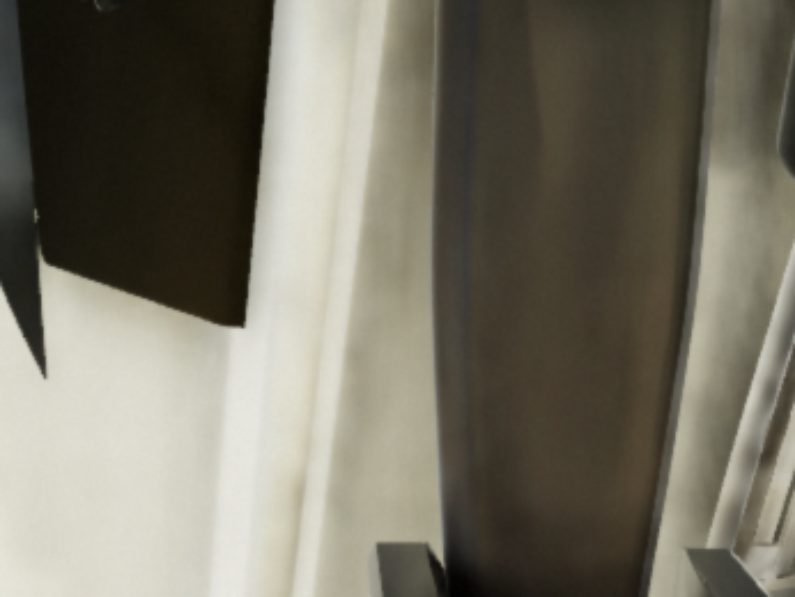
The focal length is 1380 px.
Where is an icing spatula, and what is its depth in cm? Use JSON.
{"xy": [566, 40], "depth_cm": 14.1}
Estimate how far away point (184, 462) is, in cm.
20.3
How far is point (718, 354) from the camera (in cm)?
19.6
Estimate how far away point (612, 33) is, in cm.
14.1
